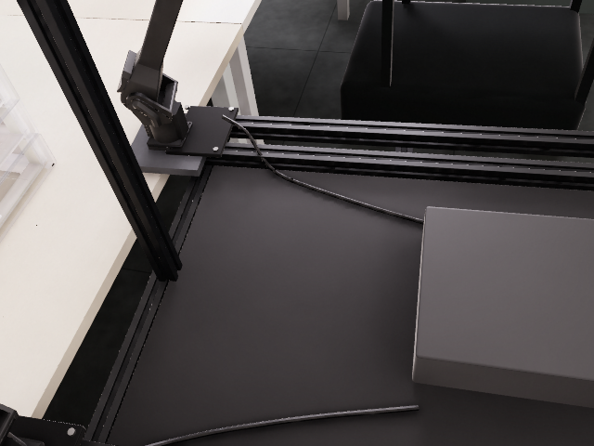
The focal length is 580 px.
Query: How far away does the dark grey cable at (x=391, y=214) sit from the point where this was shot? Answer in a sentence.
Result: The camera is separated from the dark grey cable at (x=391, y=214) by 88.3 cm.
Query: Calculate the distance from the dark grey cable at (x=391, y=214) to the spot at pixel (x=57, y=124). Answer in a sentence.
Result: The distance of the dark grey cable at (x=391, y=214) from the spot at pixel (x=57, y=124) is about 66.8 cm.
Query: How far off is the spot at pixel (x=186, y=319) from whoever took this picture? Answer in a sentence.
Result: Relative to the camera, the spot at pixel (x=186, y=319) sits at a depth of 80.6 cm.
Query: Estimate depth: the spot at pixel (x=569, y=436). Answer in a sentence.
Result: The camera sees the spot at pixel (x=569, y=436) at a depth of 66.1 cm.
